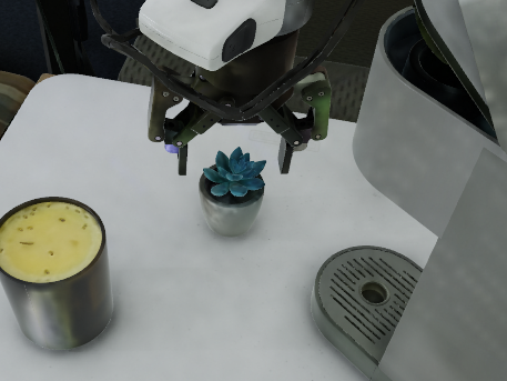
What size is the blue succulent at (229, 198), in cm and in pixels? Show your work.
True size ≈ 8.4 cm
Endpoints: (226, 236), (235, 148)
Size in pixels = √((235 - 226)² + (236 - 148)²) = 88 px
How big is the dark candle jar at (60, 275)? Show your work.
True size ≈ 12.7 cm
Endpoints: (29, 200), (88, 341)
Size in pixels = √((88 - 29)² + (341 - 200)²) = 153 px
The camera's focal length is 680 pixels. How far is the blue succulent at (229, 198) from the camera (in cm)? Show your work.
Distance from the camera = focal length · true size / size in pixels = 680 · 8.4 / 88 = 64.9 cm
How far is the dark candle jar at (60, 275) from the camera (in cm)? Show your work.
Distance from the camera = focal length · true size / size in pixels = 680 · 12.7 / 153 = 56.4 cm
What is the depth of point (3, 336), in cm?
59.1
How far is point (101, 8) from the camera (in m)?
2.071
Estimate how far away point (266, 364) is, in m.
0.585
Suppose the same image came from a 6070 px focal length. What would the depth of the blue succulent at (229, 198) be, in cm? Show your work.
Distance from the camera = focal length · true size / size in pixels = 6070 · 8.4 / 88 = 579.4 cm
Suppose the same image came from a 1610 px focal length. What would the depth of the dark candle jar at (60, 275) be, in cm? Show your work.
Distance from the camera = focal length · true size / size in pixels = 1610 · 12.7 / 153 = 133.6 cm
